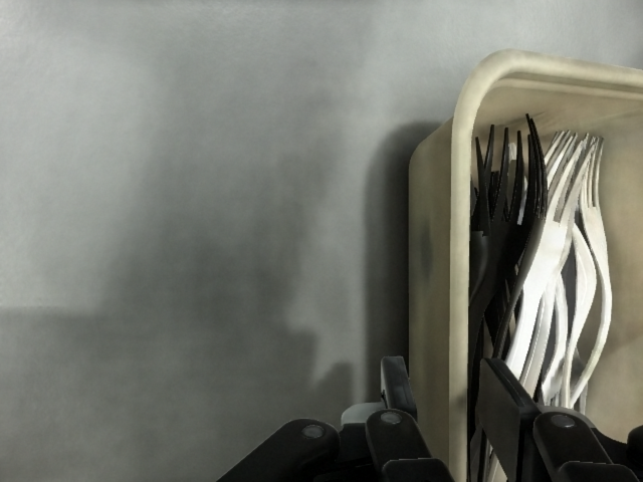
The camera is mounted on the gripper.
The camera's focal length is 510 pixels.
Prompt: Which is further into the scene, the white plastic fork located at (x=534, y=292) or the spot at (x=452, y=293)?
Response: the white plastic fork located at (x=534, y=292)

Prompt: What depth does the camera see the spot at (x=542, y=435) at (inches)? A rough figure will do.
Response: 4 in

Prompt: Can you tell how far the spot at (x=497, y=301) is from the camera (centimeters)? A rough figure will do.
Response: 21 cm

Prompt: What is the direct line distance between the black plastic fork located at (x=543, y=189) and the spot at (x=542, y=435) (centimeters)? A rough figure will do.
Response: 10 cm

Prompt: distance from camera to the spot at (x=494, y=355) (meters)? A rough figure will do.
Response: 0.19 m

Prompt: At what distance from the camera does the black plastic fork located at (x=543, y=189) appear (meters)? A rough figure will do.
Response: 0.19 m

